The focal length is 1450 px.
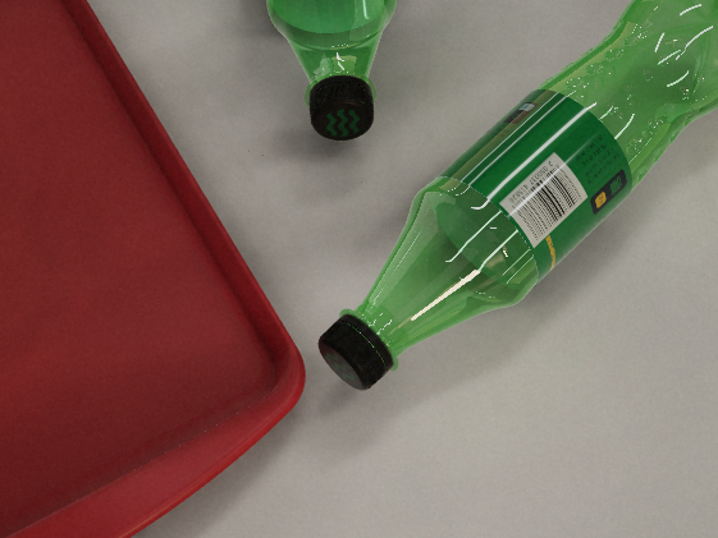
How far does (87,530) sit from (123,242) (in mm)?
157

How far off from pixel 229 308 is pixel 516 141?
0.477ft

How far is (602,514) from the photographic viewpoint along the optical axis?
56.3 centimetres

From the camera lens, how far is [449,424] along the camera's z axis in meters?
0.593

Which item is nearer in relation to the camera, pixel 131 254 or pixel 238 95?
pixel 131 254

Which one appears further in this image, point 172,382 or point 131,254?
point 131,254

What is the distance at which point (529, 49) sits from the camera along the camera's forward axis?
2.306ft

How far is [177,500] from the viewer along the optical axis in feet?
1.832

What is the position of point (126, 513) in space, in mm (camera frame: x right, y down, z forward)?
(-89, 94, 554)

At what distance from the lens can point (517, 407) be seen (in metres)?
0.594

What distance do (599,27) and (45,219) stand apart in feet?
0.922

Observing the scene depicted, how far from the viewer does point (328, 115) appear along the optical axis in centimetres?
64.5

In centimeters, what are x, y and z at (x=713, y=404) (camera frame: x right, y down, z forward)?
(14.3, 5.5, 58.4)

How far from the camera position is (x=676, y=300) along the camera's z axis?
61.4 cm

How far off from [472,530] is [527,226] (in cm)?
12.2

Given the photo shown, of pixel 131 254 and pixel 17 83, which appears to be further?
pixel 17 83

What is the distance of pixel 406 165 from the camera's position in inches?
26.44
